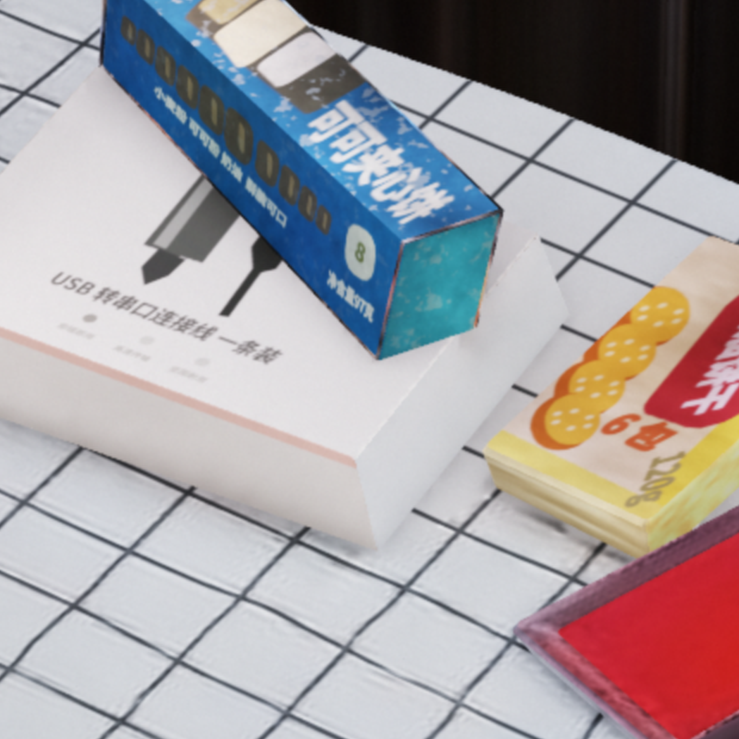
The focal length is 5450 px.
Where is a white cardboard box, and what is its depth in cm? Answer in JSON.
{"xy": [259, 379], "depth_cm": 201.9}
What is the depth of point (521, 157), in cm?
219.1
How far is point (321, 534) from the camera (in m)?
2.024
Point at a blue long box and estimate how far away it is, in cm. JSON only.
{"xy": [200, 14], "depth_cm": 210.6}
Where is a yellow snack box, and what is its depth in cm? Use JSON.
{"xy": [607, 429], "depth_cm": 204.1}
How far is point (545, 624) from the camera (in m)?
1.974
